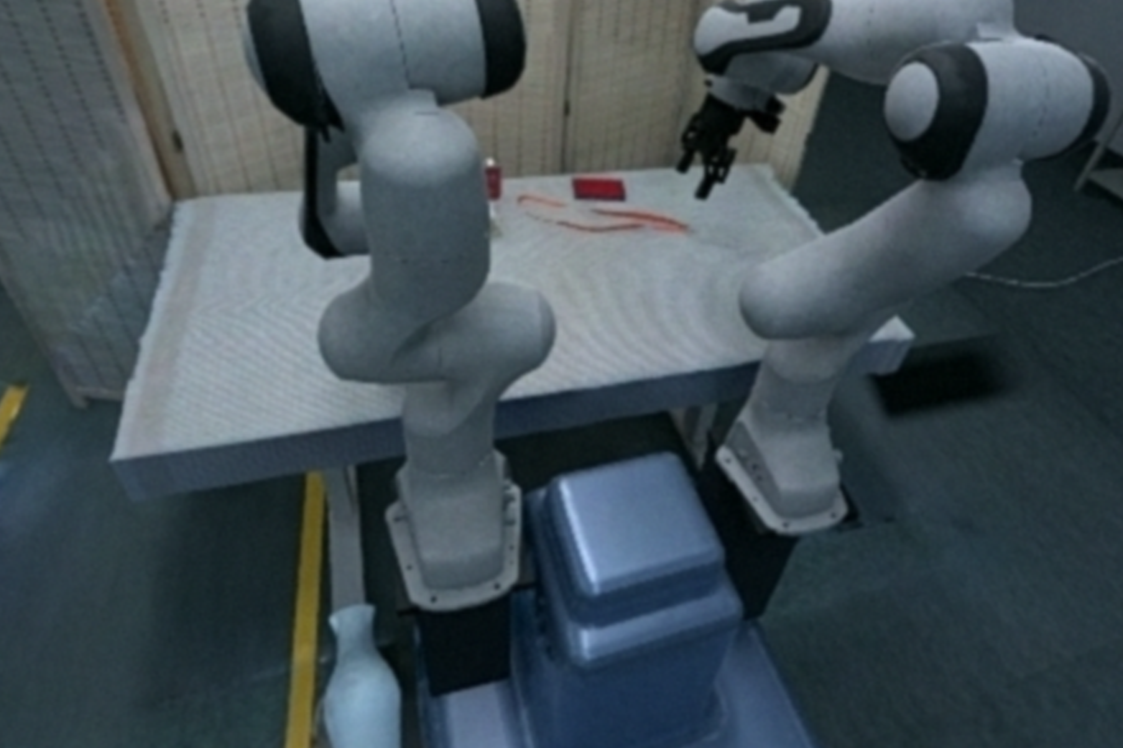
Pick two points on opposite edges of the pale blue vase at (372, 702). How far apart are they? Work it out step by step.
Real span ≈ 14.0 cm
Endpoints: (324, 702), (400, 702)
Span in the image = 400 - 324 = 76 px
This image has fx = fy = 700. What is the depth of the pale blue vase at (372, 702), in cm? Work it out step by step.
Depth = focal length · real span / span in the image = 700 · 14.0 / 76 = 128.9 cm
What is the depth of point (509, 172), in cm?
193.6
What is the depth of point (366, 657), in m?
1.399
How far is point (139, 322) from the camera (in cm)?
173.6
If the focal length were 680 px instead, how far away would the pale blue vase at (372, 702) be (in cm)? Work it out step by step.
Depth = focal length · real span / span in the image = 680 · 14.0 / 76 = 125.3 cm
